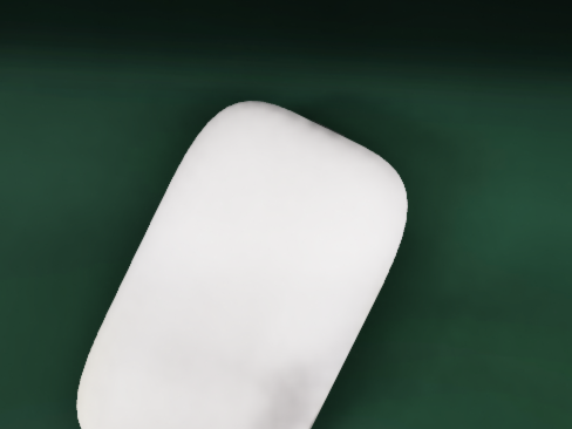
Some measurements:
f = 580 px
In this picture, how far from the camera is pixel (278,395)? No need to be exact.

13 centimeters

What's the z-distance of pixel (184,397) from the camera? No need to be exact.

13 centimeters

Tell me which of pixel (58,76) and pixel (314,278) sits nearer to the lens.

pixel (314,278)

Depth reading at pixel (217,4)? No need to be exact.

17 centimeters

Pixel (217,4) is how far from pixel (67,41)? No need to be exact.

4 centimeters

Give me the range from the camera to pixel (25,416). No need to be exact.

17 centimeters

